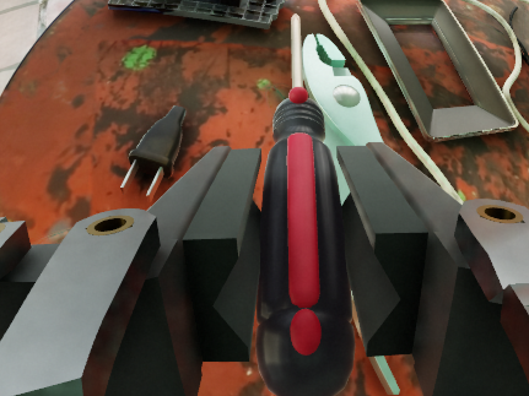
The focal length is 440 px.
nearer jaws the cream cable vs the dark grey switch faceplate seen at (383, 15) = The cream cable.
hand lateral shift for the black power plug = Left: 69 millimetres.
